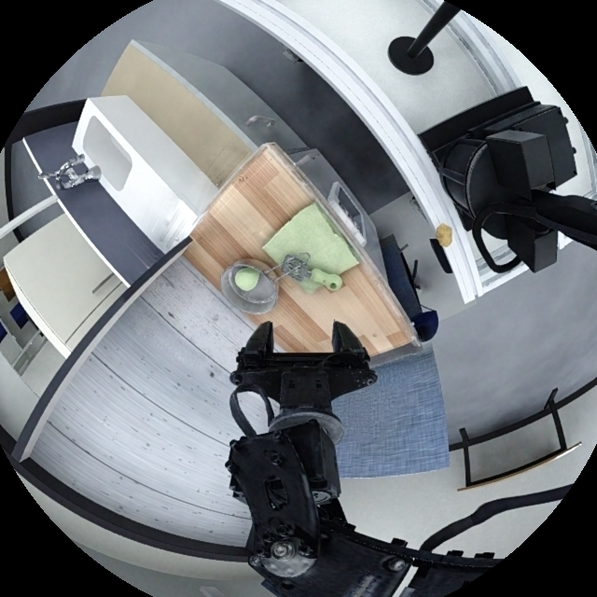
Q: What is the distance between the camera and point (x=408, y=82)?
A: ~17cm.
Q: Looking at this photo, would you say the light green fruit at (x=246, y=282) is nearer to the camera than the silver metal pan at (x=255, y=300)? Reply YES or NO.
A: YES.
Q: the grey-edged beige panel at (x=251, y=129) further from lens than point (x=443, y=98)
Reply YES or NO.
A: YES.
